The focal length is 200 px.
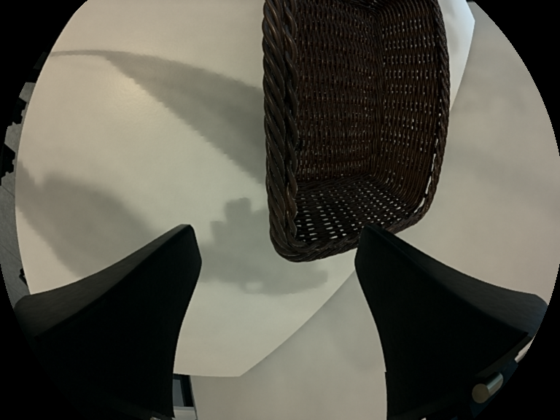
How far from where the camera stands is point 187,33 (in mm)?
110

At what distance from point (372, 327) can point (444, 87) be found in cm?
37.3

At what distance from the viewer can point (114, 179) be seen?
0.464 feet

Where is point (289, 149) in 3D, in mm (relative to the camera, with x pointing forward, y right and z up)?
(99, 5, 32)

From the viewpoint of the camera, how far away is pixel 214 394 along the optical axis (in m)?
0.50

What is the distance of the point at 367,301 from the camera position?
65 mm

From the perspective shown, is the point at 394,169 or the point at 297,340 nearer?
the point at 394,169

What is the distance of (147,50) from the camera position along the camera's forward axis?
10.4 centimetres

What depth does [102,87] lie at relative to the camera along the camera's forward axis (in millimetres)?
100

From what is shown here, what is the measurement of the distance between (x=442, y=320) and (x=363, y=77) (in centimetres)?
24.1

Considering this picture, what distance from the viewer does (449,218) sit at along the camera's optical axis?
25.3cm

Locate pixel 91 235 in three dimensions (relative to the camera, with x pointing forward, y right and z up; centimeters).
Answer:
(14.9, -21.4, -2.9)

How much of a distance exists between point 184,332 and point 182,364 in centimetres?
16.3

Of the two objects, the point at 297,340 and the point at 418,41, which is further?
the point at 297,340

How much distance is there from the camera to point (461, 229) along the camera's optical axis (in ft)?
0.75

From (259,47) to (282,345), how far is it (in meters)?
0.57

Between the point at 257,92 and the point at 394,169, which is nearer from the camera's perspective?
the point at 257,92
